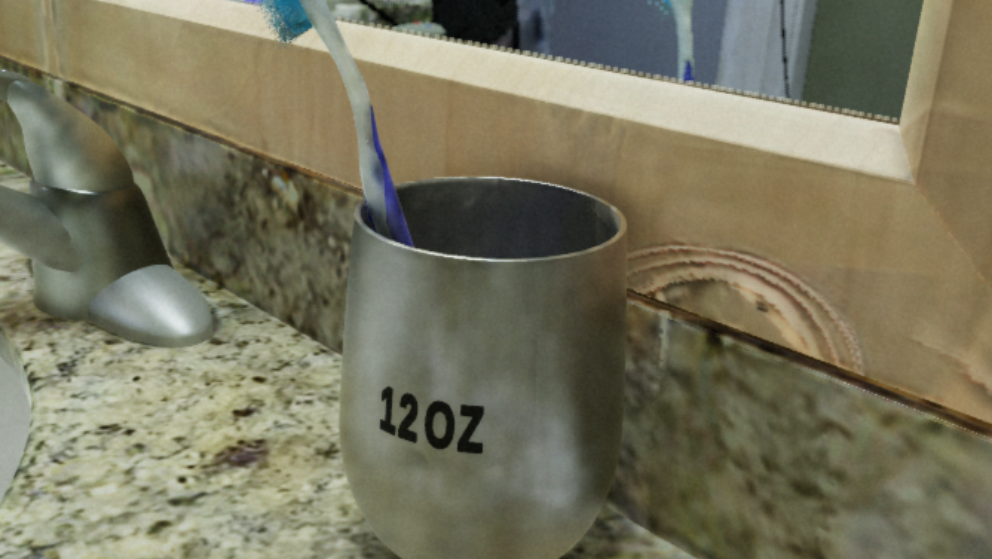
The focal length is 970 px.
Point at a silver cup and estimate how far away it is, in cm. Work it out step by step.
Pixel: (529, 402)
Endpoints: (341, 372), (625, 386)
Size in pixels = √((625 − 341)² + (386 − 372)²) = 284 px
True size ≈ 8.1 cm
Depth = focal length × true size ÷ size in pixels = 970 × 8.1 ÷ 284 = 27.7 cm
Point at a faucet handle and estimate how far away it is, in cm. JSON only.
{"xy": [74, 165], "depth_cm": 44.5}
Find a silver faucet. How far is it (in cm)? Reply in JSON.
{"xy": [97, 250], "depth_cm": 45.6}
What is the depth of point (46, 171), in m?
0.446
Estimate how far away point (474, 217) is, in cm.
31.9
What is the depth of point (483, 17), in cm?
34.8
